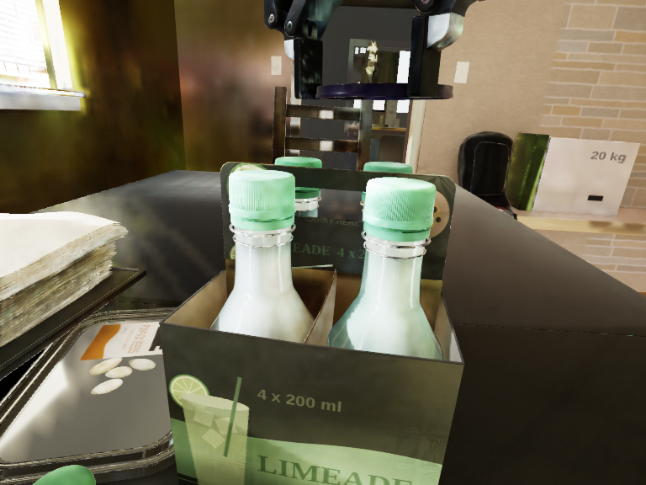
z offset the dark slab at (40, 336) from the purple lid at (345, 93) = 37 mm
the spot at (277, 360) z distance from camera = 131 mm
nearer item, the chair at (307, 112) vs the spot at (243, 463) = the spot at (243, 463)
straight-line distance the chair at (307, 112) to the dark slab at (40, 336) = 1382 mm
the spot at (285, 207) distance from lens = 135 mm
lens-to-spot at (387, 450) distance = 137 mm
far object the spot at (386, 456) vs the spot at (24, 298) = the spot at (24, 298)
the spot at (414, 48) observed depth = 186 mm
